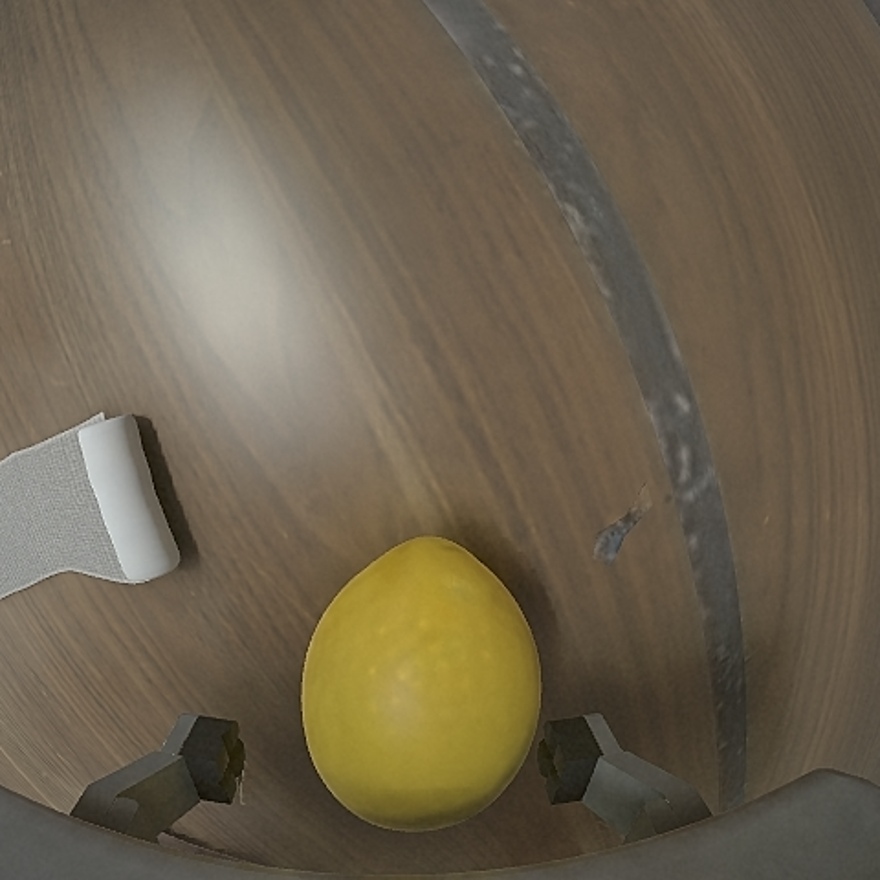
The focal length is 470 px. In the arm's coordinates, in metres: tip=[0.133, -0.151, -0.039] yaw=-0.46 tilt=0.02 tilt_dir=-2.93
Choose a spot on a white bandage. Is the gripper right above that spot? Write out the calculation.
White bandage: at (24, 536)
Going straight down, the gripper lands at: (392, 666)
Error right in the image ≈ -0.134 m
Error up in the image ≈ 0.035 m
Image right, in the arm's axes = (cos(yaw), sin(yaw)) = (cos(-0.46), sin(-0.46)) = (0.896, -0.444)
Image up, in the arm's axes = (-sin(yaw), cos(yaw)) = (0.444, 0.896)
Move = error right · image right + error up · image up = -0.134 · (0.896, -0.444) + 0.035 · (0.444, 0.896) = (-0.105, 0.091) m
Target = tip + move = (0.133, -0.151) + (-0.105, 0.091) = (0.028, -0.060) m
Length of the move = √((-0.105)² + 0.091²) = 0.139 m
Lined up (within 0.02 m)? 0.139 ≥ 0.02, so no
